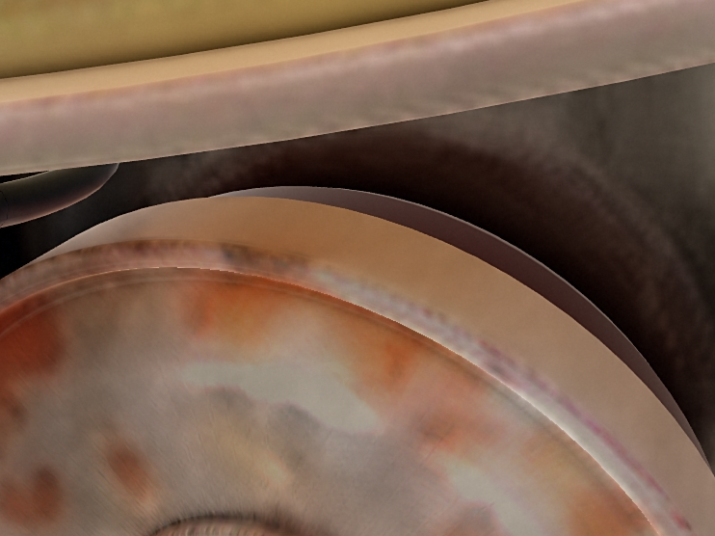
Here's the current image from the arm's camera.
Compared with point (547,262), is point (688,490) closer to the camera? Answer yes or no.
yes
Point (359,156) farther than point (610,331) by?
1.1 inches
Compared to point (541,21), how much farther from the lens is point (341,345)?
2.0 inches
does the camera sit more than 3 inches from point (124,315)
Answer yes or no.
yes
Distance between point (359,156) and point (341,345) please
1.9 inches
